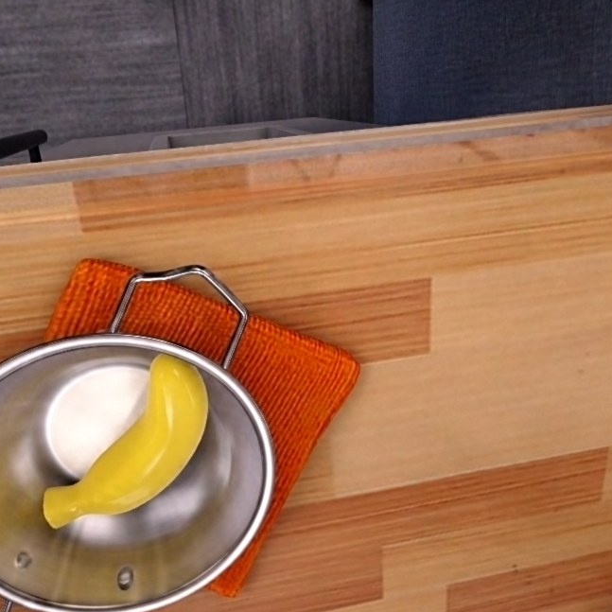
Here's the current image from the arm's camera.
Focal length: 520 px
Roughly how far is the yellow banana @ (147, 451) from the spot at pixel (178, 111) in the actual scene? 25.0 inches
Roughly how far is the spot at pixel (7, 545) from the spot at pixel (258, 439) in the actual scene? 3.4 inches
Roughly how far is the spot at pixel (347, 535) from the spot at pixel (395, 191) in the actual scene? 5.7 inches
Roughly how far is the spot at pixel (591, 264) from the spot at pixel (340, 390) in the actual scene? 4.2 inches
